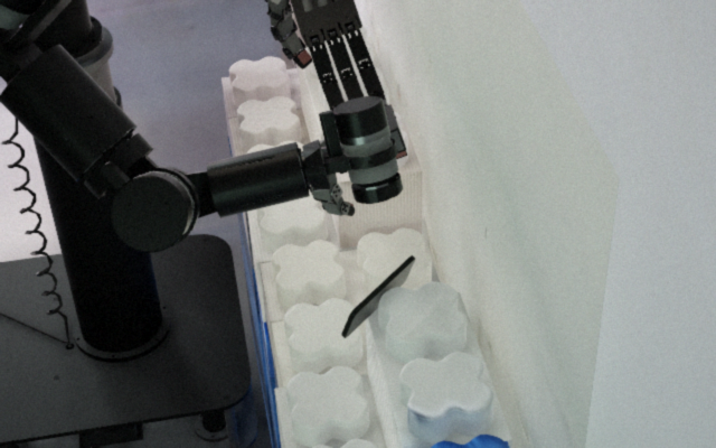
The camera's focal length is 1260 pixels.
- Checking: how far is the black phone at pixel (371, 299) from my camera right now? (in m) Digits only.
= 1.85
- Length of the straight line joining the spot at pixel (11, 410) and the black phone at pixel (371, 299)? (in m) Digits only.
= 0.97
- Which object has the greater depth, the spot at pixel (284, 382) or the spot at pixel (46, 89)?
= spot at pixel (284, 382)
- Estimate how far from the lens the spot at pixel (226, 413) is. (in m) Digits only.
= 2.49
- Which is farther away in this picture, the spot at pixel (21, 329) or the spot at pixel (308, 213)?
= spot at pixel (21, 329)
